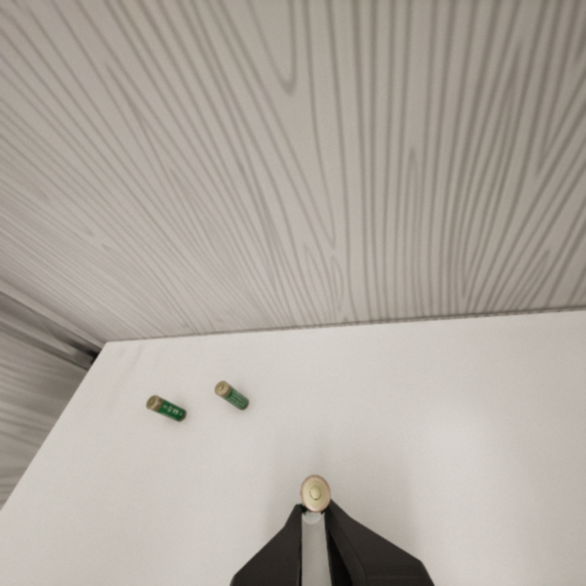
The green battery seen at (311, 491) appears at a camera distance of 4.7 in.
The distance of the point at (331, 459) from the green battery seen at (311, 491) is about 4.9 in.
Of the point at (424, 431) and the point at (331, 24), the one sitting further away is the point at (424, 431).
Along the camera's viewing axis, the point at (3, 380) is 13.8 in out.
Measured from the camera, the farther of the point at (57, 210) and the point at (467, 21) is the point at (57, 210).
The estimated depth of the point at (331, 459) from the camera is 9.0 in.
The actual distance between the point at (424, 431) and the point at (331, 24) is close to 11.0 in.
The picture puts the point at (428, 52) at a depth of 5.2 in.
